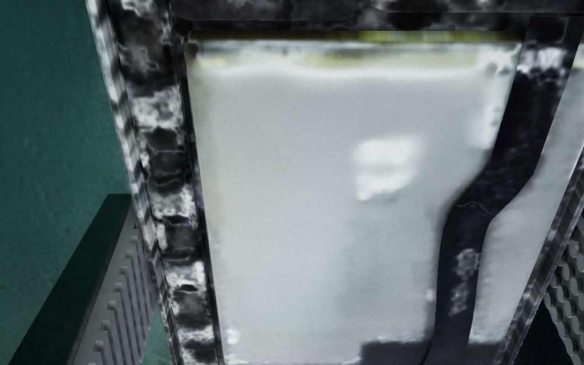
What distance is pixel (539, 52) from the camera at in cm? 9.1 cm
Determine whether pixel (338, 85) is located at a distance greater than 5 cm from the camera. yes
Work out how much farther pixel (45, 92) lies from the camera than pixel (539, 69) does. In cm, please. 8.1 cm
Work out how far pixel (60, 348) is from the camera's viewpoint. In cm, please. 9.3 cm
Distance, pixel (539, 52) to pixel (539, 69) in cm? 0.3 cm
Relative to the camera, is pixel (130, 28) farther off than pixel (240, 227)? no
